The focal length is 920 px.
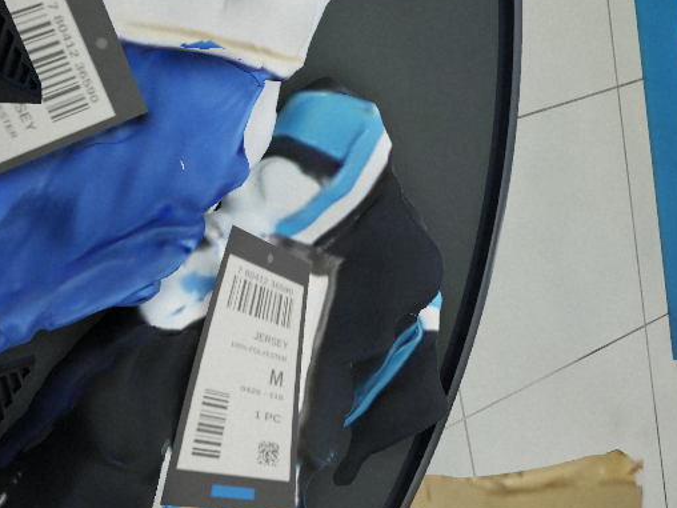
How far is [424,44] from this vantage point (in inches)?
16.17

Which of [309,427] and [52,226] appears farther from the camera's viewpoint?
[309,427]

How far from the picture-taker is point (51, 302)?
30.8 centimetres

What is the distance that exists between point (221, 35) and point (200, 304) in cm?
10.8

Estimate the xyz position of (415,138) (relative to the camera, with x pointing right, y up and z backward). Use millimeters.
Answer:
(35, 52, -414)

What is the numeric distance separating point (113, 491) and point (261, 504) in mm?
64

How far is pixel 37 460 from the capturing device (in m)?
0.33

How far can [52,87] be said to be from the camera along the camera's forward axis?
0.921ft

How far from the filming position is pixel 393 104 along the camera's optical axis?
1.332 ft

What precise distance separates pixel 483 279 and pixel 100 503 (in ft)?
0.67

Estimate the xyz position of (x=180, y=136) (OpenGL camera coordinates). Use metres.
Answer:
(-0.052, 0.038, -0.301)

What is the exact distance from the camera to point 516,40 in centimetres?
42.9

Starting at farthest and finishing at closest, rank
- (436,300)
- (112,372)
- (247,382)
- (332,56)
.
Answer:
1. (436,300)
2. (332,56)
3. (247,382)
4. (112,372)

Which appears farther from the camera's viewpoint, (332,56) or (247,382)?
(332,56)

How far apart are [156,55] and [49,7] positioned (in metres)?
0.04

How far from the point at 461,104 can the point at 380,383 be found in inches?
5.27

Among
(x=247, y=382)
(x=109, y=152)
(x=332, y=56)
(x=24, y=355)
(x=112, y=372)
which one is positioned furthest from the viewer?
(x=332, y=56)

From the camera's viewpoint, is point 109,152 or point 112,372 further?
point 112,372

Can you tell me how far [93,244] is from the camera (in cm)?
30.4

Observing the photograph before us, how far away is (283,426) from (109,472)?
74 millimetres

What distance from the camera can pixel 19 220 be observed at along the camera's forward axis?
30.4 centimetres

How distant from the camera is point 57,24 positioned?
0.904 feet

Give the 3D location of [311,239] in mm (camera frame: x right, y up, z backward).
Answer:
(-11, 6, -366)
